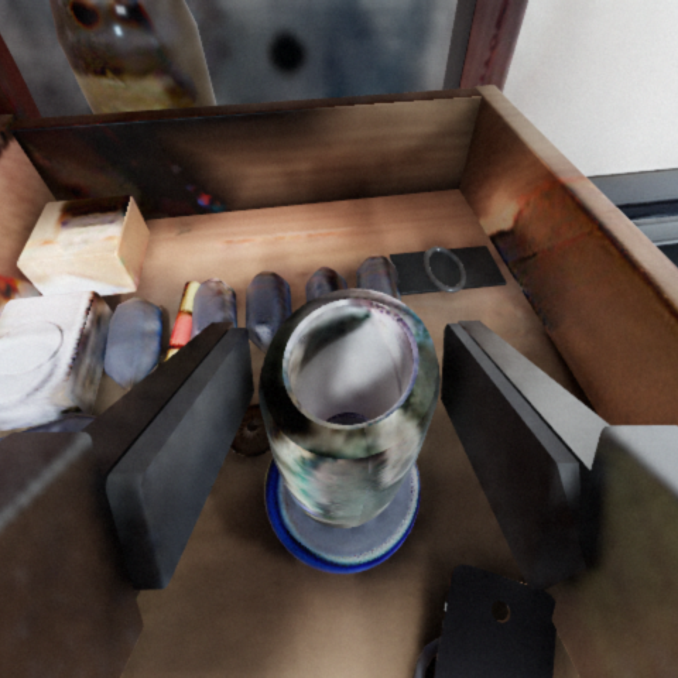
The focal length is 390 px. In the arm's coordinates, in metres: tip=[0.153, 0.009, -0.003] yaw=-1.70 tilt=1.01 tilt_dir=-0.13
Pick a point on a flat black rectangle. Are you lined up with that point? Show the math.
Flat black rectangle: pixel (428, 273)
Where the gripper would land, going straight down: (347, 456)
Offset right in the picture ≈ 0.038 m
Offset up in the picture ≈ 0.089 m
Picture right, in the arm's axes = (cos(yaw), sin(yaw)) = (cos(-1.70), sin(-1.70)) = (-0.129, -0.992)
Picture up, in the arm's axes = (-sin(yaw), cos(yaw)) = (0.992, -0.129)
Move = offset right * picture right + offset up * picture up = 0.038 * (-0.129, -0.992) + 0.089 * (0.992, -0.129) = (0.083, -0.049) m
Target = tip + move = (0.153, 0.009) + (0.083, -0.049) = (0.236, -0.040) m
Distance to move = sqrt(0.083^2 + (-0.049)^2) = 0.096 m
Lined up (within 0.02 m)? 0.096 >= 0.02, so no
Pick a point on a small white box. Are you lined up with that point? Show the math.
Small white box: pixel (12, 383)
Where the gripper would land, going straight down: (347, 456)
Offset right in the picture ≈ -0.109 m
Offset up in the picture ≈ 0.023 m
Picture right, in the arm's axes = (cos(yaw), sin(yaw)) = (cos(-1.70), sin(-1.70)) = (-0.129, -0.992)
Picture up, in the arm's axes = (-sin(yaw), cos(yaw)) = (0.992, -0.129)
Move = offset right * picture right + offset up * picture up = -0.109 * (-0.129, -0.992) + 0.023 * (0.992, -0.129) = (0.037, 0.105) m
Target = tip + move = (0.153, 0.009) + (0.037, 0.105) = (0.190, 0.114) m
Distance to move = sqrt(0.037^2 + 0.105^2) = 0.111 m
Lined up (within 0.02 m)? 0.111 >= 0.02, so no
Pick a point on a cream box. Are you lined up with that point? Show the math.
Cream box: pixel (85, 256)
Where the gripper would land, going straight down: (347, 456)
Offset right in the picture ≈ -0.105 m
Offset up in the picture ≈ 0.080 m
Picture right, in the arm's axes = (cos(yaw), sin(yaw)) = (cos(-1.70), sin(-1.70)) = (-0.129, -0.992)
Picture up, in the arm's axes = (-sin(yaw), cos(yaw)) = (0.992, -0.129)
Move = offset right * picture right + offset up * picture up = -0.105 * (-0.129, -0.992) + 0.080 * (0.992, -0.129) = (0.093, 0.094) m
Target = tip + move = (0.153, 0.009) + (0.093, 0.094) = (0.246, 0.103) m
Distance to move = sqrt(0.093^2 + 0.094^2) = 0.132 m
Lined up (within 0.02 m)? 0.132 >= 0.02, so no
